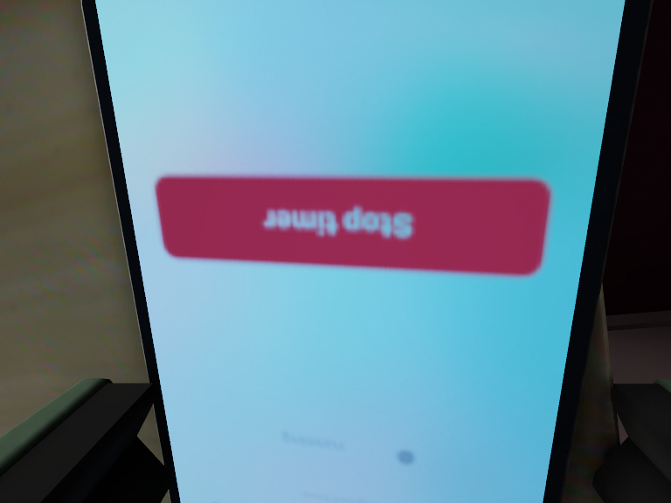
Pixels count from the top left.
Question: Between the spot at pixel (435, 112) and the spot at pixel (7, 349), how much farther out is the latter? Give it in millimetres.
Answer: ~48 mm

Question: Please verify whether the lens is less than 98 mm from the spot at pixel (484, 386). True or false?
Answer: True

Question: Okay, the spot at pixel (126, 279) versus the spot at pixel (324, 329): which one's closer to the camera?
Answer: The spot at pixel (324, 329)

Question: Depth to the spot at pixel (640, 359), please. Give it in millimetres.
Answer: ~545 mm

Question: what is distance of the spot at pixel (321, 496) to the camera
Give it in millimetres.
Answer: ~65 mm

